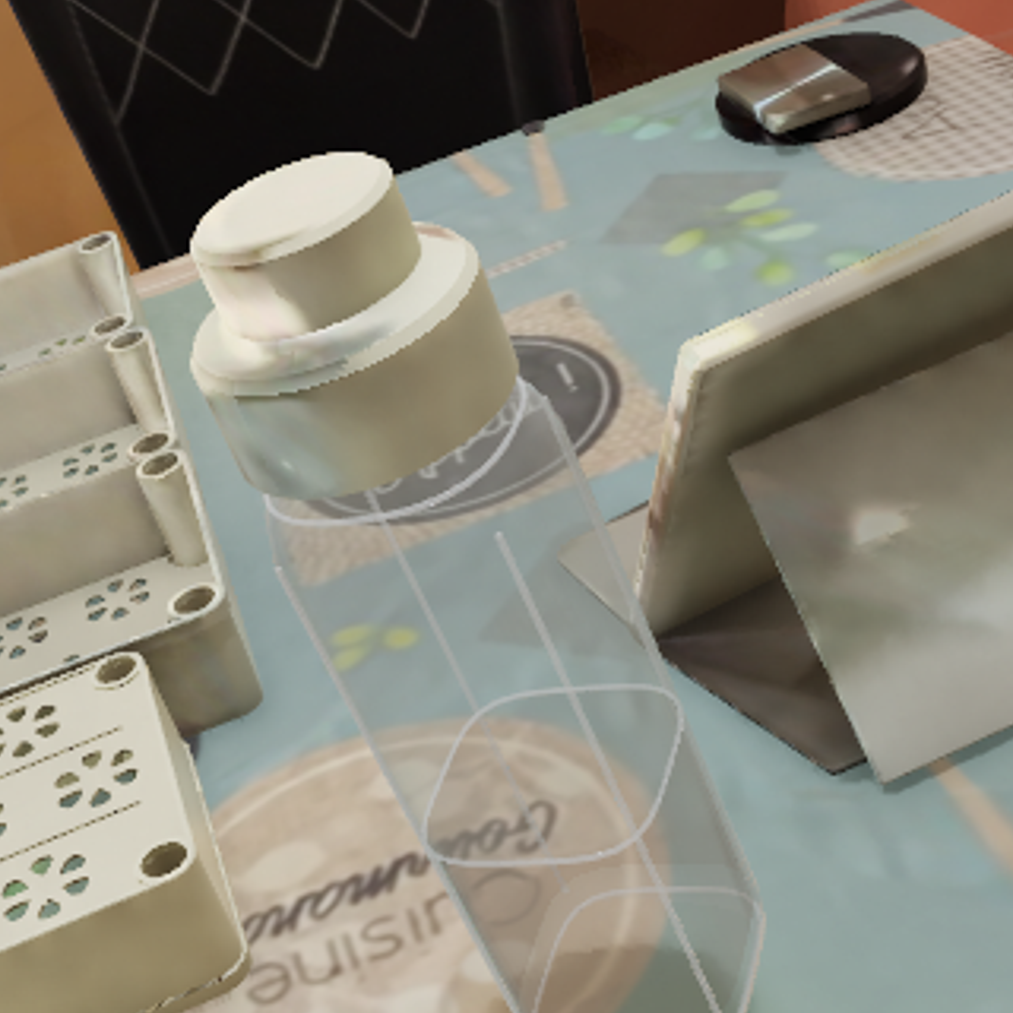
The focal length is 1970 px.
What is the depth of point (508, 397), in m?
0.445
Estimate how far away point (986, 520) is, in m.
0.596
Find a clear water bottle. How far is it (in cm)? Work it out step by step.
Position in the image: (593, 834)
Endpoints: (405, 813), (673, 686)
Size in pixels = √((673 - 405)² + (813 - 686)²) = 297 px
Physical size ≈ 7.7 cm
Distance = focal length × physical size / size in pixels = 1970 × 7.7 / 297 = 51.1 cm
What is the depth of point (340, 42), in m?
1.419
